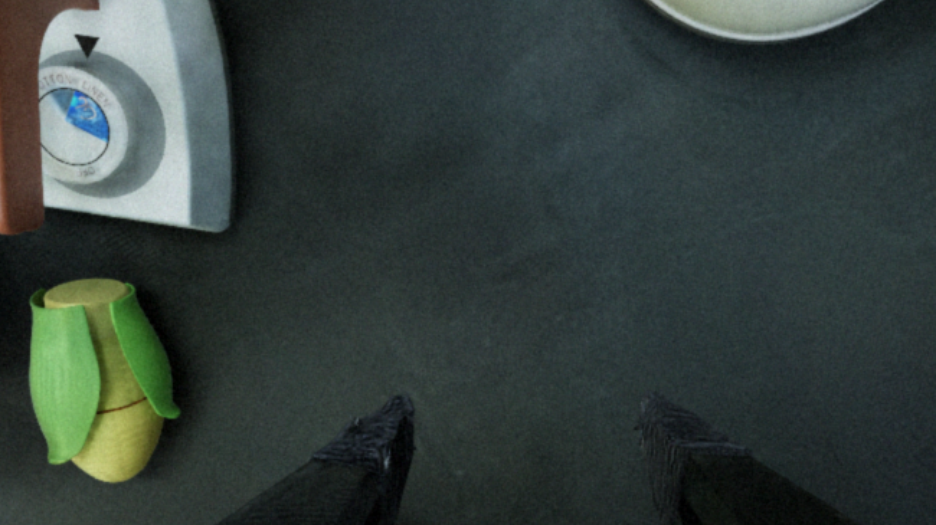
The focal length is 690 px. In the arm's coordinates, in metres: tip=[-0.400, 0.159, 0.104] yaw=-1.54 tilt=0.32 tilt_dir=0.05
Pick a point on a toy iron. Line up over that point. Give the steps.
Toy iron: pixel (134, 68)
Where the gripper would land: (516, 269)
Gap right in the image ≈ -0.121 m
Gap up in the image ≈ 0.072 m
Image right, in the arm's axes = (cos(yaw), sin(yaw)) = (cos(-1.54), sin(-1.54)) = (0.031, -1.000)
Image up, in the arm's axes = (-sin(yaw), cos(yaw)) = (1.000, 0.031)
Move = gap right × image right + gap up × image up = -0.121 × (0.031, -1.000) + 0.072 × (1.000, 0.031) = (0.068, 0.123) m
New position = tip + move = (-0.400, 0.159) + (0.068, 0.123) = (-0.332, 0.282) m
Distance to move = √(0.068² + 0.123²) = 0.141 m
Lined up before moving (within 0.02 m)? 0.141 ≥ 0.02, so no
